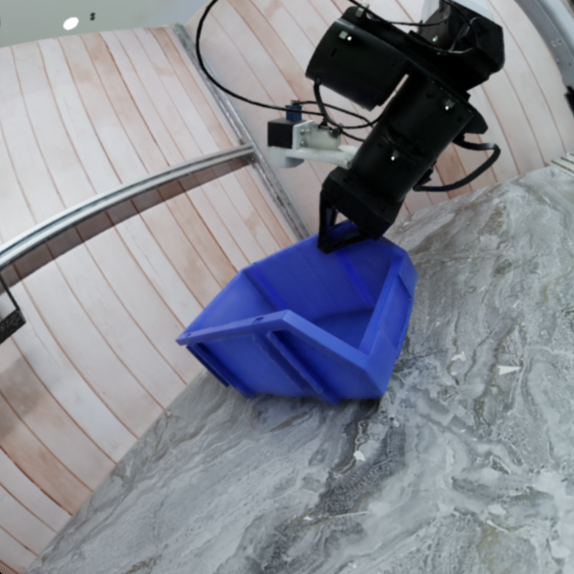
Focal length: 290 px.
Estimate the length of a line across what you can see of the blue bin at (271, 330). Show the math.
Real size ≈ 17.6 cm
Edges: (288, 396), (303, 239)
Size in pixels = √((303 - 288)² + (396 - 239)²) = 158 px
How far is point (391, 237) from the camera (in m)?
0.609
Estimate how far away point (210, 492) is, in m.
0.216
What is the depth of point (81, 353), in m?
0.377
